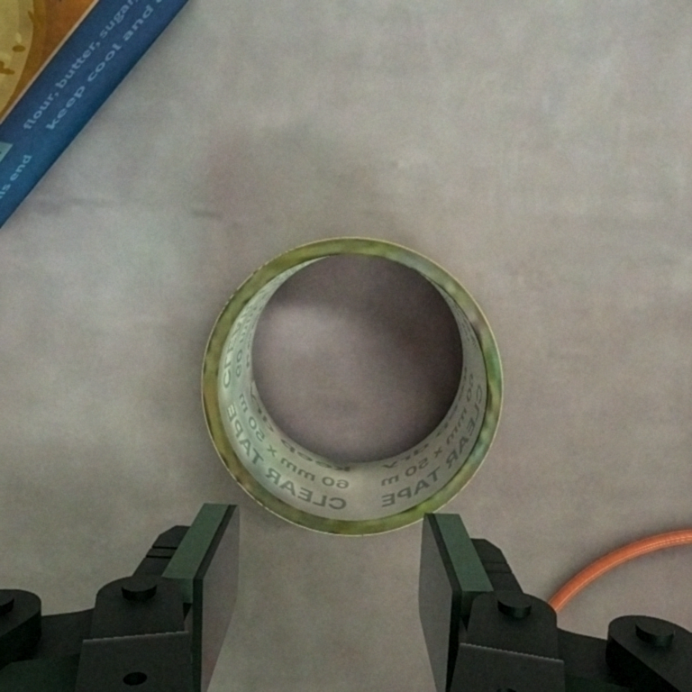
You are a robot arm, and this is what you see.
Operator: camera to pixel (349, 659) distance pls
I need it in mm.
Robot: 286 mm or so.
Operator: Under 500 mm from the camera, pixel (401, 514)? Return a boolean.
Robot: true
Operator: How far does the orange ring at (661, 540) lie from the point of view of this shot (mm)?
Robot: That's 271 mm.
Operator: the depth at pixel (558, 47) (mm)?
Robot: 256 mm or so.
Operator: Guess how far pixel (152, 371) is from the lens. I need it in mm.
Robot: It's about 275 mm away.
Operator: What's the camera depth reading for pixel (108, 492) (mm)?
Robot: Somewhere near 282 mm.
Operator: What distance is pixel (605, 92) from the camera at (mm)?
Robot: Looks like 257 mm.
